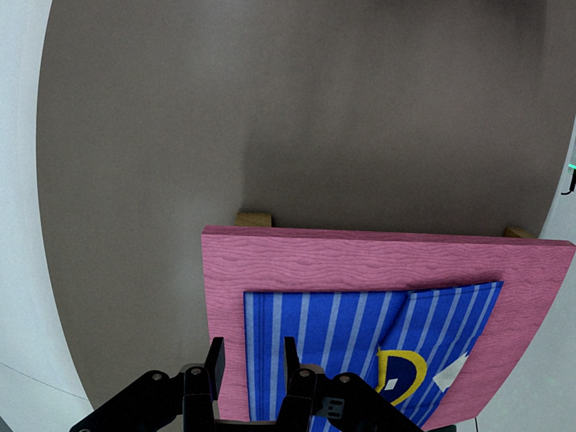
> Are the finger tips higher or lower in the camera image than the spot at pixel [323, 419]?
higher
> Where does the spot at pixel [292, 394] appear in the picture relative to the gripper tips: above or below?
below
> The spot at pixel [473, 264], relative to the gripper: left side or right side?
right
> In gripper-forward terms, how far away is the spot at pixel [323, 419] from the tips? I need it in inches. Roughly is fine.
6 in
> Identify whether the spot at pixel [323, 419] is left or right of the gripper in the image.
right
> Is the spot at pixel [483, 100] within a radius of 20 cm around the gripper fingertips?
no
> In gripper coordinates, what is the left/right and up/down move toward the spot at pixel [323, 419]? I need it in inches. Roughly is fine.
right by 3 in and down by 9 in
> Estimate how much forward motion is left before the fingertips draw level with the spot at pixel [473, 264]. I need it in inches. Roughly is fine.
3 in
